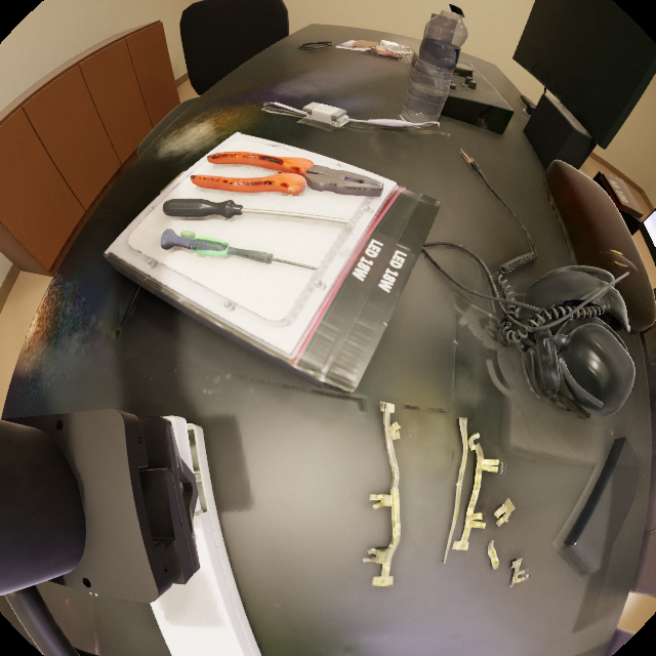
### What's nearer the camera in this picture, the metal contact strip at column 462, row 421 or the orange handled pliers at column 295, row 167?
The metal contact strip.

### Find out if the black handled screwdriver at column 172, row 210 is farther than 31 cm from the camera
No.

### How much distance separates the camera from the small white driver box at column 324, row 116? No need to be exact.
36 cm.

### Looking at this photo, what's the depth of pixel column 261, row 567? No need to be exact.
17 cm.

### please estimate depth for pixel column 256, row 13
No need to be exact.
65 cm.

